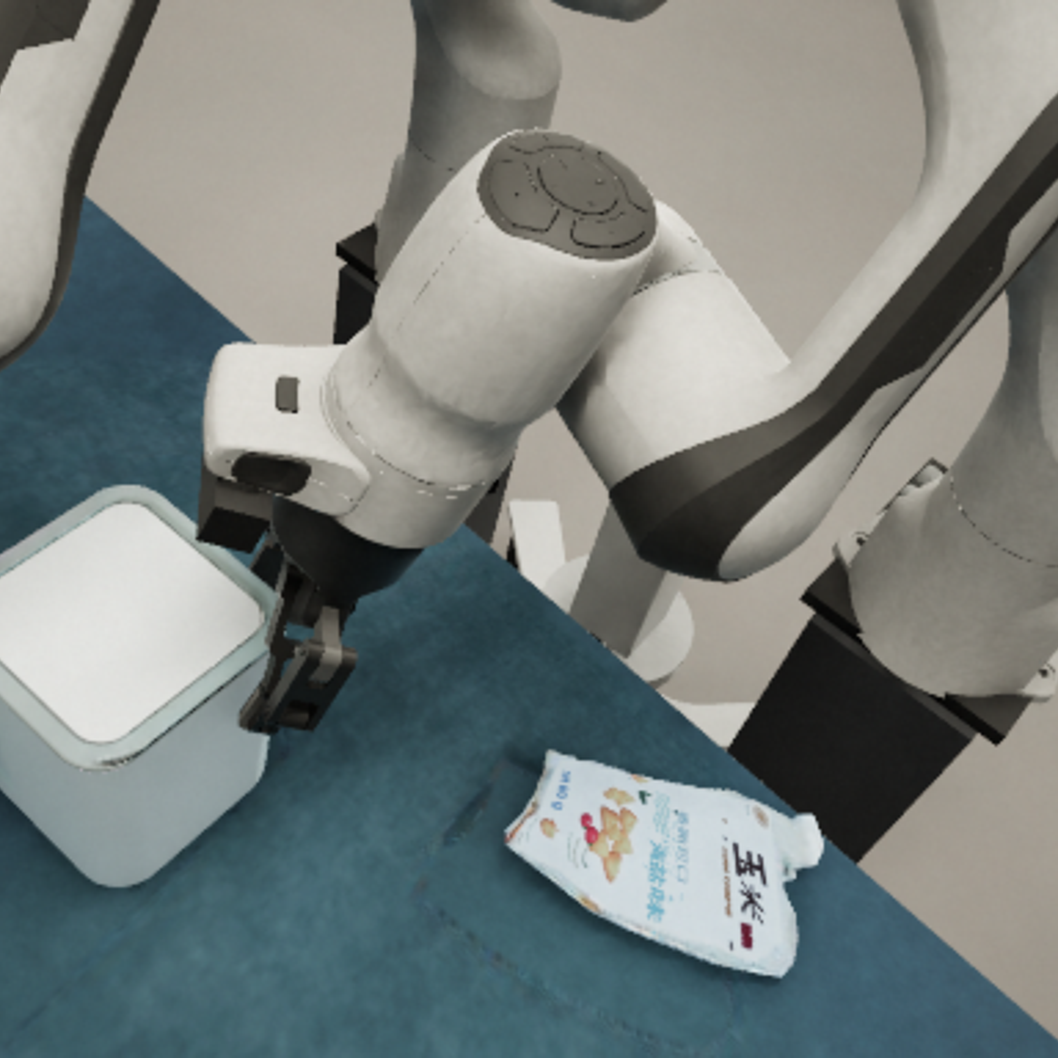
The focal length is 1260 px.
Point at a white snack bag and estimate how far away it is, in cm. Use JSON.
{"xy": [712, 902], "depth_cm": 75.3}
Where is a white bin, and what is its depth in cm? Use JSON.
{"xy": [108, 825], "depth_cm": 65.4}
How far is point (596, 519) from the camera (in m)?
1.923
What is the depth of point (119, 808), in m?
0.642
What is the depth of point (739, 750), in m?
1.081
